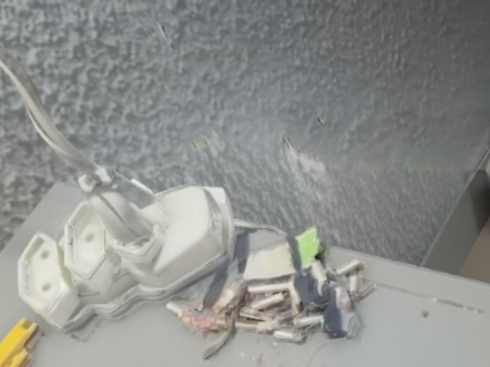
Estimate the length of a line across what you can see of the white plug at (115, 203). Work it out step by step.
Actual span ~ 2.4 cm
Endpoints: (97, 215), (141, 187)
Span in pixels = sqrt((141 - 97)**2 + (215 - 187)**2) = 52 px
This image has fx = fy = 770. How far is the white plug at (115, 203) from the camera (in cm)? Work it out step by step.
Depth = focal length * actual span / span in pixels = 770 * 2.4 / 52 = 35.5 cm
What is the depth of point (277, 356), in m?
0.34
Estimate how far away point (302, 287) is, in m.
0.34
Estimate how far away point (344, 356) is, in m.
0.33
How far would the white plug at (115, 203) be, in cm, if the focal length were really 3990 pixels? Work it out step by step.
Depth = focal length * actual span / span in pixels = 3990 * 2.4 / 52 = 184.2 cm
